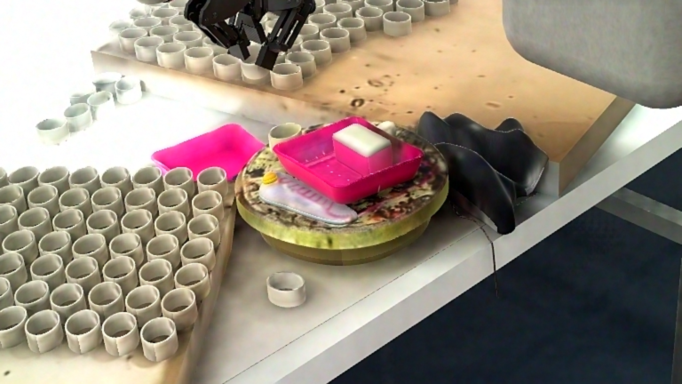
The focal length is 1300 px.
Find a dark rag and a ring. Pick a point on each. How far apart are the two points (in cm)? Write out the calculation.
Dark rag: pixel (491, 165), depth ≈ 126.5 cm
Ring: pixel (282, 72), depth ≈ 141.3 cm
Offset in the image plane ≈ 23.3 cm
Depth offset = 141.3 − 126.5 = 14.8 cm
Straight-line distance = √(offset in the image plane² + depth offset²) = √(23.3² + 14.8²) = 27.6 cm
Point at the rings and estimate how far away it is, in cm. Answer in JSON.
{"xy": [22, 315], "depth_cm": 108.3}
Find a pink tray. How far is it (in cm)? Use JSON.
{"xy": [314, 161], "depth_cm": 123.0}
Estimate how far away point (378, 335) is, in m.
1.129
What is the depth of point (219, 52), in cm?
146.2
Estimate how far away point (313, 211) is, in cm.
115.8
